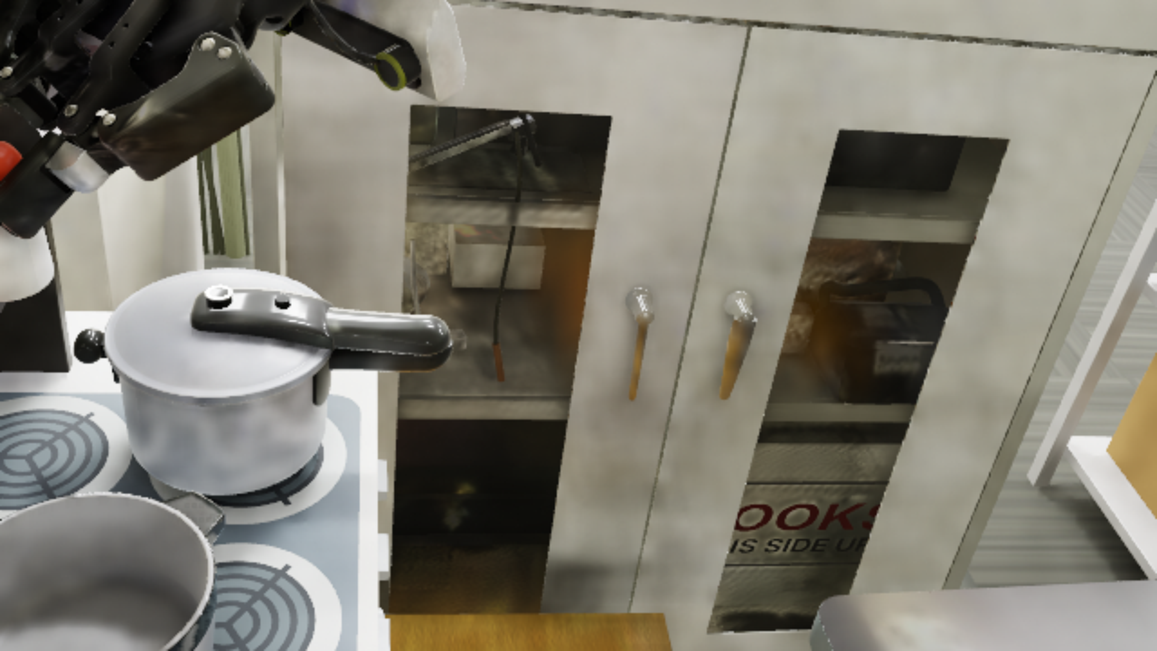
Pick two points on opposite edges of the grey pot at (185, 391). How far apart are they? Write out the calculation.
Real size ≈ 13.0 cm
Opposite edges: (202, 269), (323, 435)
Apparent size = √((323 − 202)² + (435 − 269)²) = 205 px
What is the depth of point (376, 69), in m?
0.502
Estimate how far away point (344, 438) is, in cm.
72.9
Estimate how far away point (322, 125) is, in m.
1.050
